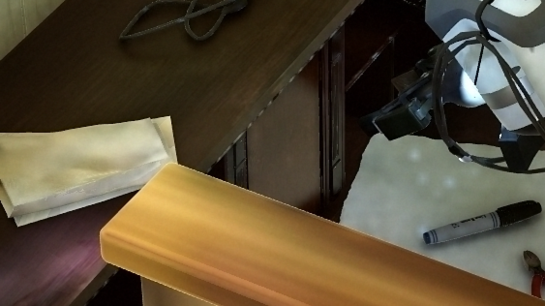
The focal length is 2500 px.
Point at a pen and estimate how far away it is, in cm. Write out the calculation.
Pixel: (442, 233)
Edges: (423, 239), (499, 218)
Size in pixels = √((499 − 423)² + (239 − 218)²) = 79 px
Physical size ≈ 8.8 cm
Distance from the camera = focal length × physical size ÷ size in pixels = 2500 × 8.8 ÷ 79 = 278.5 cm
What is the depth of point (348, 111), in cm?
288.1
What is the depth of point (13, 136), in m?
2.451
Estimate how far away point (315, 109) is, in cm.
265.7
